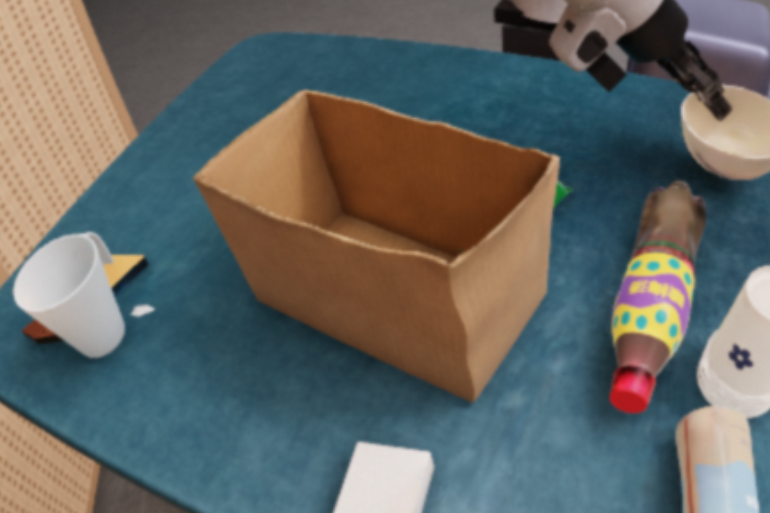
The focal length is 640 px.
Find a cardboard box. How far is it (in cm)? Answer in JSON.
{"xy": [393, 230], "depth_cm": 63.7}
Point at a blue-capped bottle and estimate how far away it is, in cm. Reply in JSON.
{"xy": [720, 494], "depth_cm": 39.0}
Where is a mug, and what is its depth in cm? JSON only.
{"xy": [75, 268], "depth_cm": 54.9}
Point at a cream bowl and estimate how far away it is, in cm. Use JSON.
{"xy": [754, 123], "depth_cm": 64.0}
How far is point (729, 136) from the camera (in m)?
0.655
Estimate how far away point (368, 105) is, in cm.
52.3
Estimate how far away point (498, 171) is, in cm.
49.5
